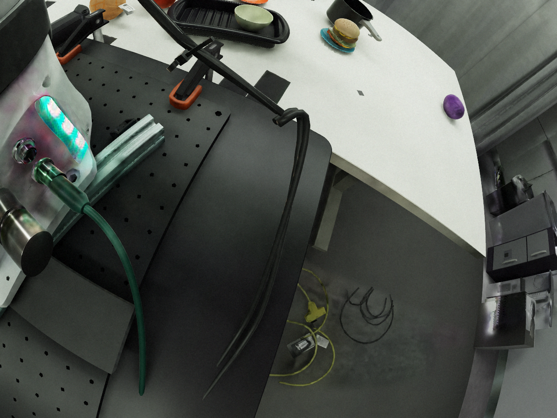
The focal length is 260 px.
distance from camera to the toy hamburger at column 342, row 36 (m): 0.506
distance from camera to the pale green bowl at column 257, row 15 (m): 0.448
distance from camera to the surface at column 386, row 390 (m): 1.065
